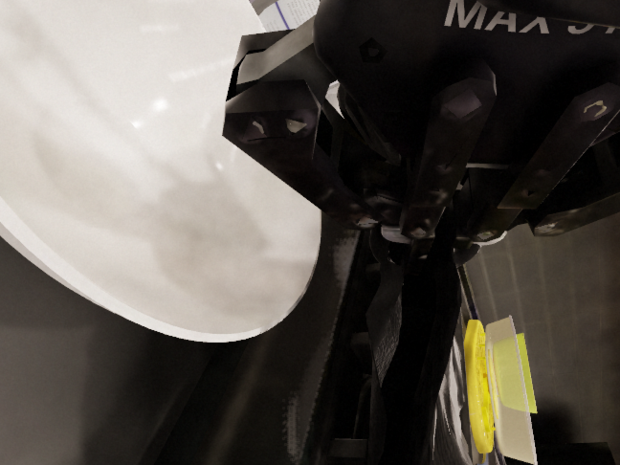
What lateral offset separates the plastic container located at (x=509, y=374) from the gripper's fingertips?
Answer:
15.7cm right
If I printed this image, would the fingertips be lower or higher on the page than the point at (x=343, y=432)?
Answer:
higher
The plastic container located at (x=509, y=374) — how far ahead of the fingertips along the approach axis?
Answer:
30.3cm
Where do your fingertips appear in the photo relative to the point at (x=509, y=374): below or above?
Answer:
above
